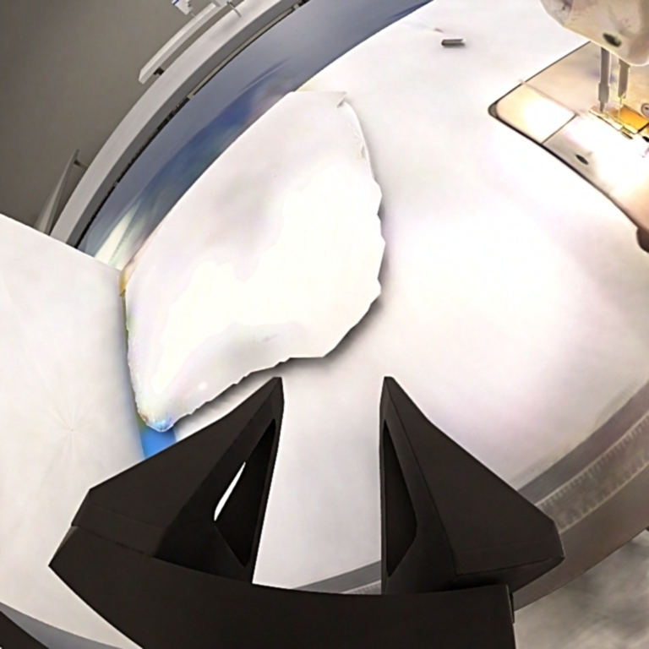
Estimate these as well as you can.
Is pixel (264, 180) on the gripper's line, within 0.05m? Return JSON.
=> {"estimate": false}
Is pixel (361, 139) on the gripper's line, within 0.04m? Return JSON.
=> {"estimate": false}
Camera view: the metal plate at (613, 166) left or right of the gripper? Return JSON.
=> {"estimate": "right"}
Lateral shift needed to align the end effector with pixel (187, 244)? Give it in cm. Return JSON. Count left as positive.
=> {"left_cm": 17.3}
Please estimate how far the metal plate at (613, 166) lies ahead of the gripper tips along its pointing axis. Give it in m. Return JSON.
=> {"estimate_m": 0.114}
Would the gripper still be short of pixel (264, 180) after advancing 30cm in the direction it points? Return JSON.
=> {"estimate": false}
